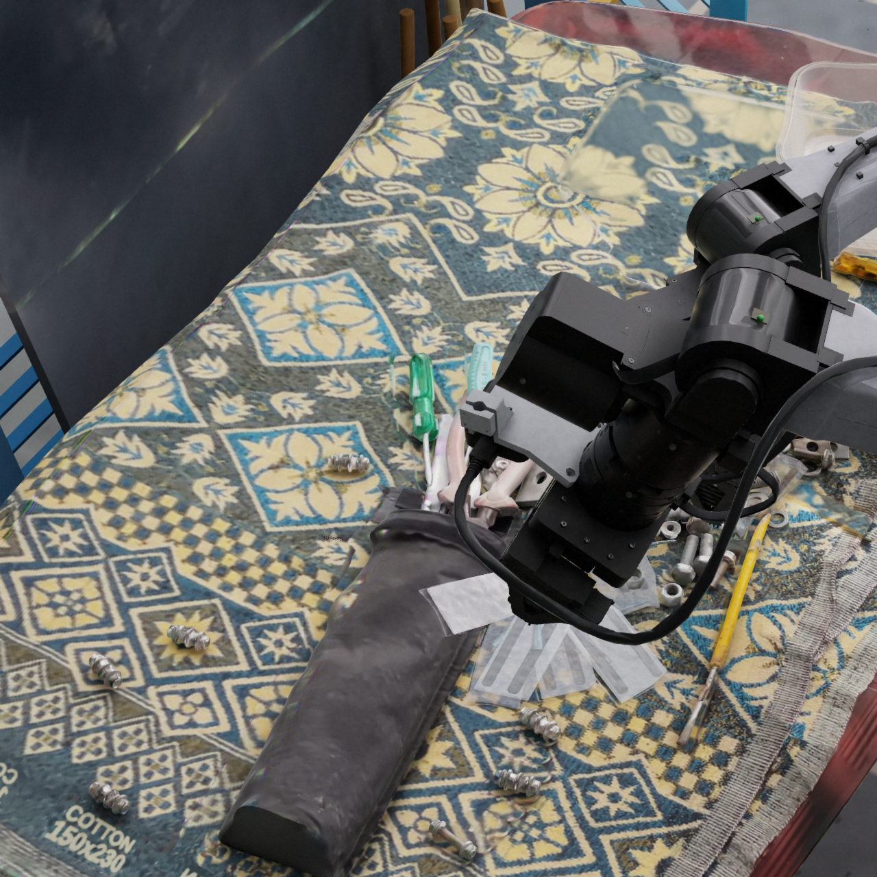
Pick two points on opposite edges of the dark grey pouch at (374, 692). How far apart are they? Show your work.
Actual size ≈ 10.6 cm
Endpoints: (308, 662), (435, 720)
Size in pixels = sqrt((435 - 308)^2 + (720 - 662)^2) = 140 px
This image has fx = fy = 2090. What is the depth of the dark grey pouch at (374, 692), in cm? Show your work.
Depth = focal length * actual size / size in pixels = 2090 * 10.6 / 140 = 158.2 cm
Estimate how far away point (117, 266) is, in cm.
244.0
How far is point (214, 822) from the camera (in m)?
1.53
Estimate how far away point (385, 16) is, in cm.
276.5
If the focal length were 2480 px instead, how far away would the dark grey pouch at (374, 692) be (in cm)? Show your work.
Depth = focal length * actual size / size in pixels = 2480 * 10.6 / 140 = 187.8 cm
